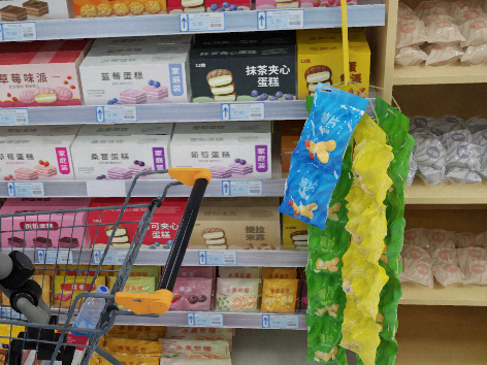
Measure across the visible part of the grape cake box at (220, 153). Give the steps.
Real size ≈ 22.9 cm
Opposite edges: (170, 153), (271, 153)
Apparent size = 271 − 170 = 101 px
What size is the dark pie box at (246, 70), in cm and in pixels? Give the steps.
Real size ≈ 22.2 cm
Opposite edges: (191, 73), (296, 69)
Apparent size = √((296 − 191)² + (73 − 69)²) = 105 px
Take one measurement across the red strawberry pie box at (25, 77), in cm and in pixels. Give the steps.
Real size ≈ 11.2 cm
Opposite edges: (24, 52), (26, 100)
Apparent size = √((26 − 24)² + (100 − 52)²) = 48 px
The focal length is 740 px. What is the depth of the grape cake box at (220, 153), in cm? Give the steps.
Distance from the camera = focal length × real size ÷ apparent size = 740 × 22.9 ÷ 101 = 167.8 cm
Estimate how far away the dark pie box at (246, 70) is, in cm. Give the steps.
Distance from the camera = focal length × real size ÷ apparent size = 740 × 22.2 ÷ 105 = 156.5 cm
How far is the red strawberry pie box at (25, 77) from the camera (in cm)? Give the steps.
Distance from the camera = focal length × real size ÷ apparent size = 740 × 11.2 ÷ 48 = 172.7 cm
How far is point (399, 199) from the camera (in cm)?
152.5
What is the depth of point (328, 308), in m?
1.77
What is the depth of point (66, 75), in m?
1.64
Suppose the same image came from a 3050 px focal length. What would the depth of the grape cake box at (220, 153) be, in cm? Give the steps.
Distance from the camera = focal length × real size ÷ apparent size = 3050 × 22.9 ÷ 101 = 691.5 cm
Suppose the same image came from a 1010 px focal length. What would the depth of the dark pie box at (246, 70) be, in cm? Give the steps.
Distance from the camera = focal length × real size ÷ apparent size = 1010 × 22.2 ÷ 105 = 213.5 cm
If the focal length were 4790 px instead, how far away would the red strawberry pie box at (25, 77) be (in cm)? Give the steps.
Distance from the camera = focal length × real size ÷ apparent size = 4790 × 11.2 ÷ 48 = 1117.7 cm
